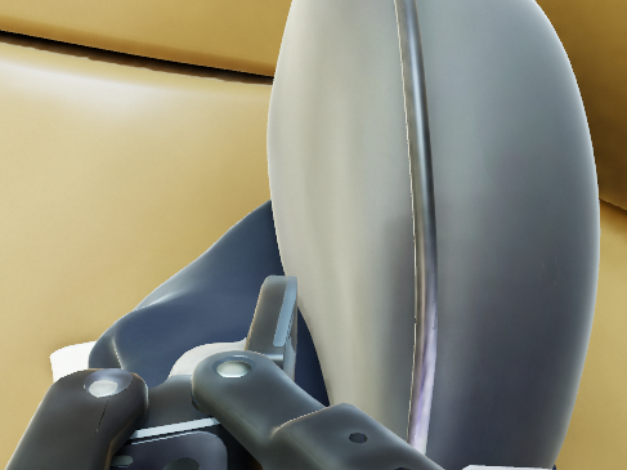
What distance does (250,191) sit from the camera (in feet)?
1.77

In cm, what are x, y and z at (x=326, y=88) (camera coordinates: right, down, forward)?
(0.4, -4.5, 22.2)

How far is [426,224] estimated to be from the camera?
16.1 centimetres

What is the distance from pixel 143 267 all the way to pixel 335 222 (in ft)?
1.04

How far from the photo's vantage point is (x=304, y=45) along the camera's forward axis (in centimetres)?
25.1

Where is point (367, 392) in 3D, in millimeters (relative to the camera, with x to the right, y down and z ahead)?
(16, 45, 206)

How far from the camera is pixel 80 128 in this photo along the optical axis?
48.2 centimetres

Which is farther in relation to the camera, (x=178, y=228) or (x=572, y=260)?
(x=178, y=228)

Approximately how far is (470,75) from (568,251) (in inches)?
1.89

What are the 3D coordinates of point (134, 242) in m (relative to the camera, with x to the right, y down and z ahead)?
(-0.125, 0.005, 0.510)

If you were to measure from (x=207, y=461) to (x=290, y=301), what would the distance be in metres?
0.04

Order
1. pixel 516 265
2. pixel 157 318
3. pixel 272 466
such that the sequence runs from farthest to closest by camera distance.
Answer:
pixel 157 318
pixel 516 265
pixel 272 466

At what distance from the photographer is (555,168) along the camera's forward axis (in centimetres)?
16.9

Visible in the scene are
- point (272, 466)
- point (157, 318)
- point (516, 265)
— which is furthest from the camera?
point (157, 318)

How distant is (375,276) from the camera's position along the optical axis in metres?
0.18

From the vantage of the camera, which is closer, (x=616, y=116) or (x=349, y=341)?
(x=349, y=341)

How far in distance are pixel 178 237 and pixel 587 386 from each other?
32.7 cm

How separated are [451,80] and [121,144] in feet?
1.19

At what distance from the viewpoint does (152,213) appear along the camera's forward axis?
1.668 feet

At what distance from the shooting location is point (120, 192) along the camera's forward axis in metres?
0.50

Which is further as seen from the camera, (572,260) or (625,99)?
(625,99)

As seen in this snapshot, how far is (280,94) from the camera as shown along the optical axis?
1.060ft

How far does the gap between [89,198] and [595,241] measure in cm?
38.4
